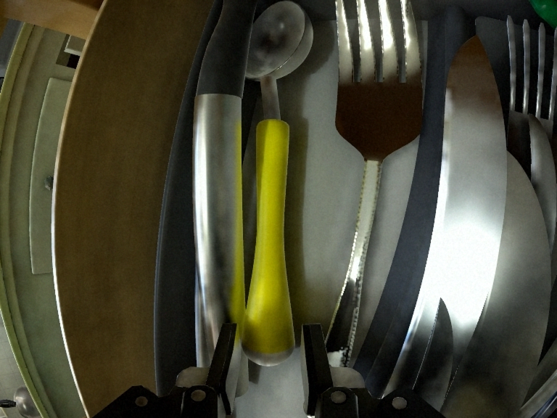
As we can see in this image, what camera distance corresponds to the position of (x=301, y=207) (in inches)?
4.80

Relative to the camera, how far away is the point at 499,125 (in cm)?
5.9

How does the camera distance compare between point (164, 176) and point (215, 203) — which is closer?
point (215, 203)

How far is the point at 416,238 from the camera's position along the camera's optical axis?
91 mm

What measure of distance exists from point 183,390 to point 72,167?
106 millimetres

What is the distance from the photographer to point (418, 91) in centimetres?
8.9

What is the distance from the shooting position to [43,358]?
1.469 feet

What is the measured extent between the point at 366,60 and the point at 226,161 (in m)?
0.075

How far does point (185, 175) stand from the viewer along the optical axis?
12.1 centimetres

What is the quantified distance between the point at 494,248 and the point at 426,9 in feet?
0.341

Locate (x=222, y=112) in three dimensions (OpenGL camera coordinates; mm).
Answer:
(-20, 35, -89)

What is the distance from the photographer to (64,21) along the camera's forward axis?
9.4cm

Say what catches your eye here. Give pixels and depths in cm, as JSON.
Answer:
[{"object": "silver handled utensil", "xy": [214, 234], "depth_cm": 9.8}, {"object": "large fork", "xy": [366, 126], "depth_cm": 10.3}, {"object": "yellow handled utensil", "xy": [268, 308], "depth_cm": 10.6}, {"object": "chef knife", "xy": [507, 374], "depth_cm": 5.4}]

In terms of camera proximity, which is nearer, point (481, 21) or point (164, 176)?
point (481, 21)

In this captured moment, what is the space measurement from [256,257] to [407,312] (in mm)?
67

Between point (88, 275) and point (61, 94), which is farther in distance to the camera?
point (61, 94)

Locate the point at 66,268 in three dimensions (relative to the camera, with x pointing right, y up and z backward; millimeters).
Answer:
(-108, -30, -100)

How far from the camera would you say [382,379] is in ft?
0.292
